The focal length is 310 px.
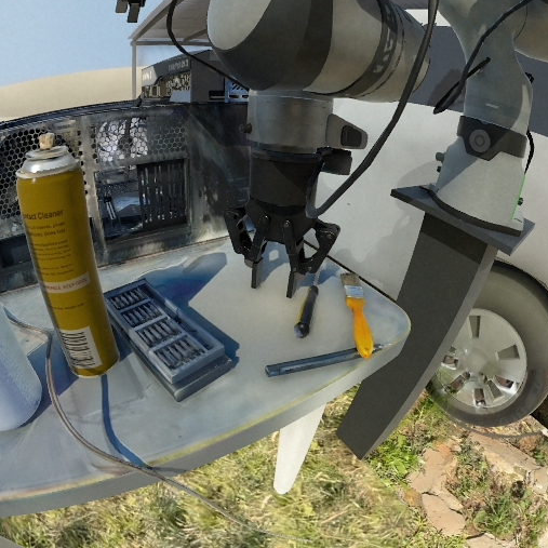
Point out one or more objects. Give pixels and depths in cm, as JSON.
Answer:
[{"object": "grey bit case", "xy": [203, 379], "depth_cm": 25.5}, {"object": "grey bit tray", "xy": [145, 326], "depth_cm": 28.3}, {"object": "paint brush", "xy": [365, 339], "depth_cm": 30.7}, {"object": "cord", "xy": [102, 453], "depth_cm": 17.3}, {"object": "dark grey rod", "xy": [310, 362], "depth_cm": 28.8}, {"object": "spray can", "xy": [62, 258], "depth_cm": 18.6}]

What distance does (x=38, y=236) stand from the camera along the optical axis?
0.558 feet

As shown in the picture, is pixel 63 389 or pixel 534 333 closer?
pixel 63 389

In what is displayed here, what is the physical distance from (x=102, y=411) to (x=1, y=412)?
0.09 metres

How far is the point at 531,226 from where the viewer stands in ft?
1.41

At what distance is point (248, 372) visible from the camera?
11.20 inches

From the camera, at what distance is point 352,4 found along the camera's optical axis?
0.385ft

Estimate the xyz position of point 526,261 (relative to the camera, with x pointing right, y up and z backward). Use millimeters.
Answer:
(685, 22, -635)

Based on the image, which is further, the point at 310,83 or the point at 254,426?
the point at 254,426

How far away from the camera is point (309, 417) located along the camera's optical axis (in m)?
0.46

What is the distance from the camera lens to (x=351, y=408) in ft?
2.67

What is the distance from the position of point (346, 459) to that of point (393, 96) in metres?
0.99

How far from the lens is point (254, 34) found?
0.401ft

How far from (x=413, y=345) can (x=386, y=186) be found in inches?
24.20

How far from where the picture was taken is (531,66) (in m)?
0.50

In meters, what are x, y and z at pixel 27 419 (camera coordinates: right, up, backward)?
(-0.209, -0.131, -0.184)

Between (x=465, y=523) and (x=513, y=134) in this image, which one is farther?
(x=465, y=523)

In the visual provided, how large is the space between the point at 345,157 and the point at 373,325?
8.18 inches
